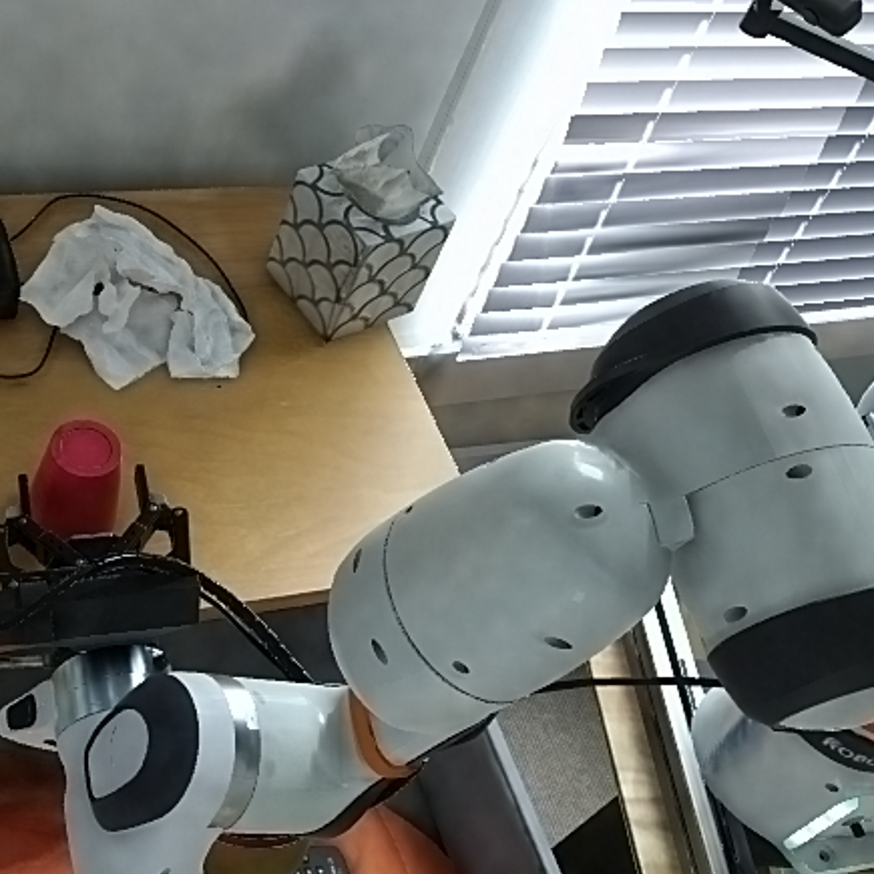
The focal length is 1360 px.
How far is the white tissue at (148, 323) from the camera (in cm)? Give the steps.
Physical size ≈ 19.2 cm
Edge pixels: (53, 243), (212, 376)
Size in the image = √((212 − 53)² + (376 − 243)²) = 207 px
Distance = focal length × physical size ÷ size in the image = 1360 × 19.2 ÷ 207 = 126.1 cm
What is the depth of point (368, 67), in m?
1.406
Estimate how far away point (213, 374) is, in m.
1.239
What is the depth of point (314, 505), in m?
1.173
